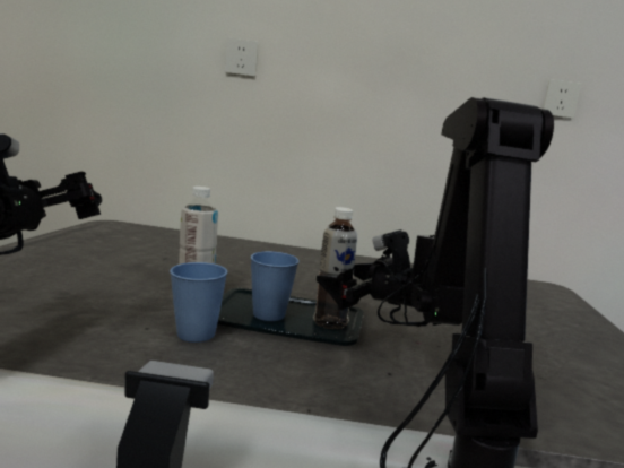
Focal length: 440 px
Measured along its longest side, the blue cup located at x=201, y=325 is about thirteen centimetres.
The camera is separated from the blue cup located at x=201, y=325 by sixty-six centimetres.
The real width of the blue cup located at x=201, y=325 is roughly seven centimetres.
